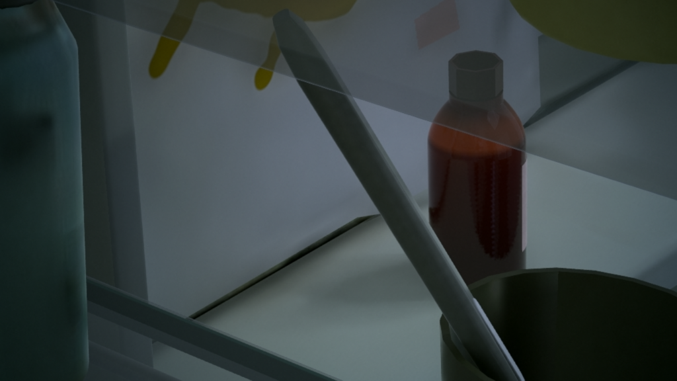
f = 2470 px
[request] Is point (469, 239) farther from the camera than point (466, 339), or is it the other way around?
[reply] point (469, 239)
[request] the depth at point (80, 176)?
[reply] 0.692 meters
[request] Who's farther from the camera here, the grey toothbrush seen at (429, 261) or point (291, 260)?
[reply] point (291, 260)
